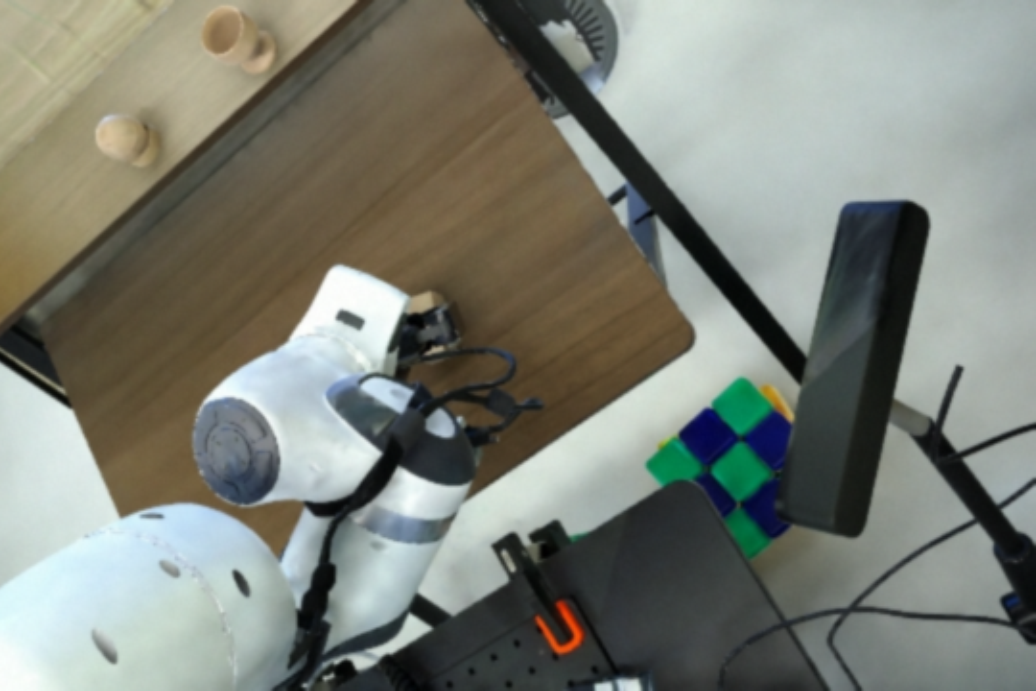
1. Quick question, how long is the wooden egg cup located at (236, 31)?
roughly 7.1 centimeters
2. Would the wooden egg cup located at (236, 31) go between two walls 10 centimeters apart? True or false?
true
